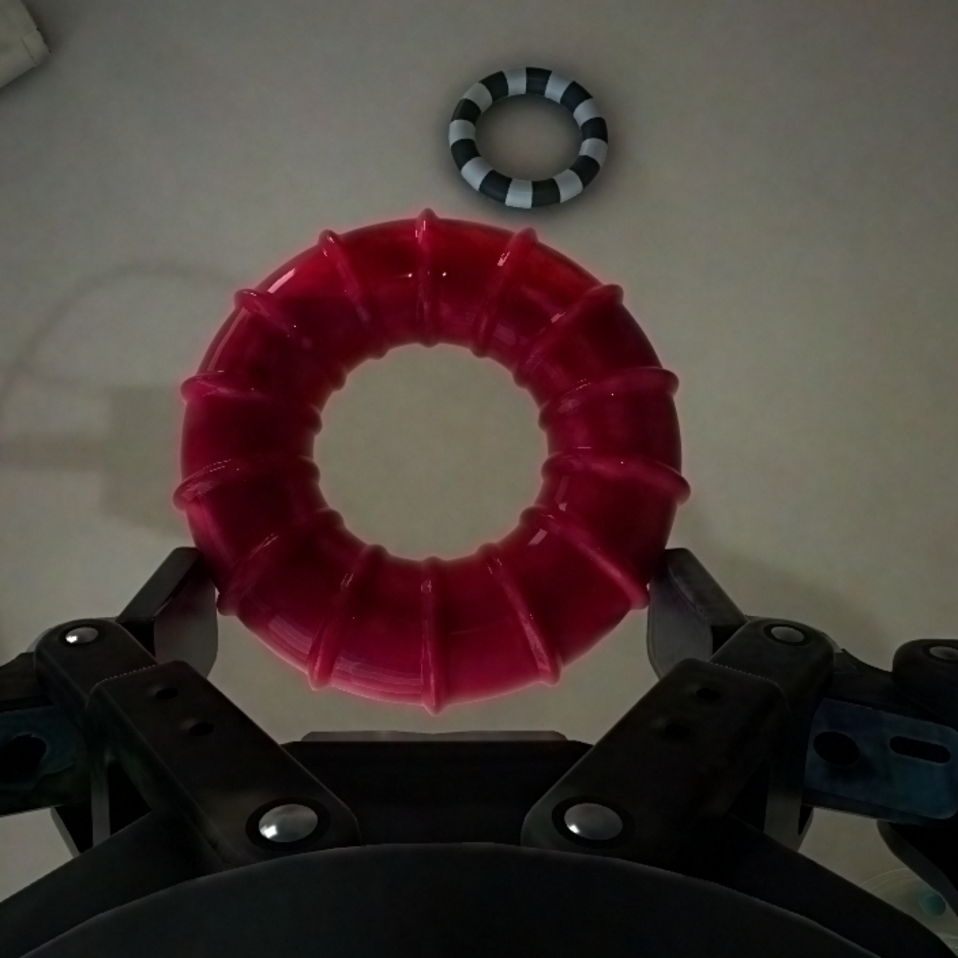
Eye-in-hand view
(1) Let me know the depth of the striped ring seen at <586, 158>.
Solution: Around 34.4 cm.
(2) narrower than 3 cm, the striped ring seen at <586, 158>? Return a boolean.
Solution: False
(3) Width across the red ring seen at <423, 290>, please.
Solution: Around 8.8 cm.
(4) Where along the depth axis is the red ring seen at <423, 290>, counting from the camera?
Solution: Around 17.1 cm.
